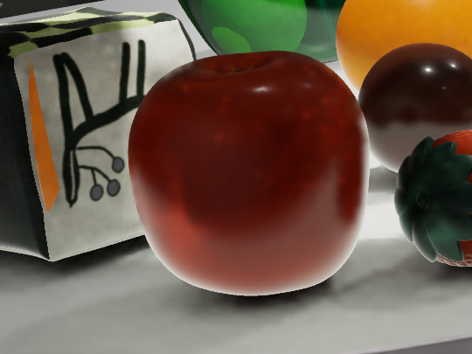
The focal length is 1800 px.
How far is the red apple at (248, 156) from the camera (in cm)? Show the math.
Actual span ≈ 7.8 cm
Edges: (241, 53), (259, 295)
Apparent span = √((259 − 241)² + (295 − 53)²) = 243 px
Distance = focal length × actual span / apparent span = 1800 × 7.8 / 243 = 57.8 cm
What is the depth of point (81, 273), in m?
0.627
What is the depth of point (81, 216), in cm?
62.3
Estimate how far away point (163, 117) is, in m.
0.541
